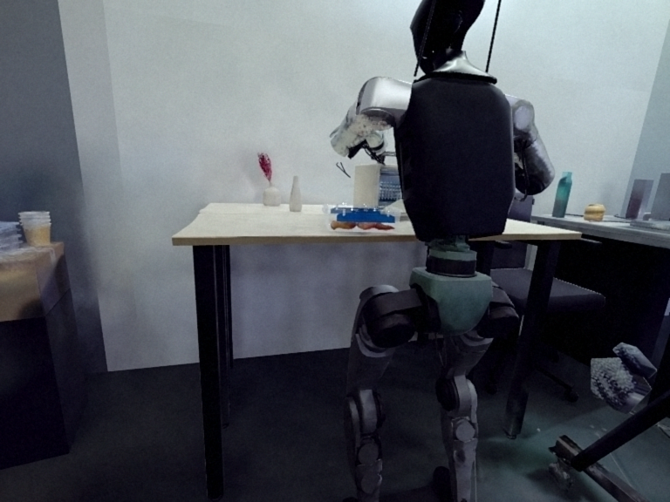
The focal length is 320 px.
- Compared with the slim white vase at 295,190, is the clear food container at 334,218 closer to the camera?
- Yep
- Assess if pixel 96,274 is at a larger distance from the camera than pixel 306,322.
- Nope
- Report the depth value at pixel 663,214. Tell me briefly.
- The photo places pixel 663,214 at a depth of 163 centimetres.
